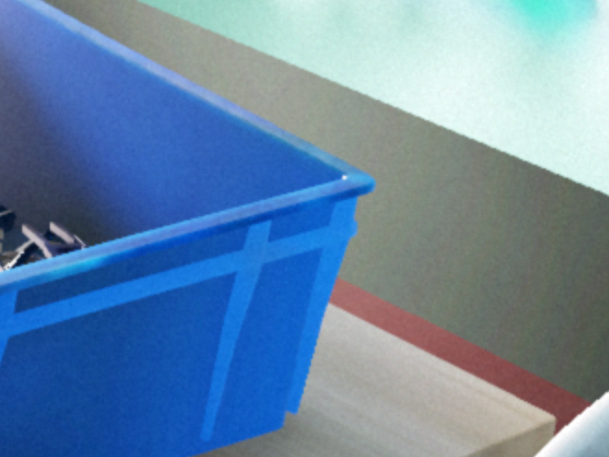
Guess how far the spot at [326, 174] is from the lens. [feet] Answer: ~5.1 feet
Range to the spot at [276, 361] in feet? Answer: ~5.2 feet
camera to the spot at [78, 184] distance pls
[feet] Answer: ~5.6 feet
What depth does the camera see the spot at [115, 424] at in feet? Answer: ~5.0 feet
please estimate depth for the spot at [169, 95]
[feet] Answer: ~5.4 feet
What's the camera's distance to the spot at [191, 141] in feet? Answer: ~5.3 feet
What's the camera depth reading for the spot at [315, 267] in feet? Answer: ~5.1 feet
Length of the straight line joining the spot at [191, 141] and the spot at [78, 184] in feet? Answer: ~0.3 feet
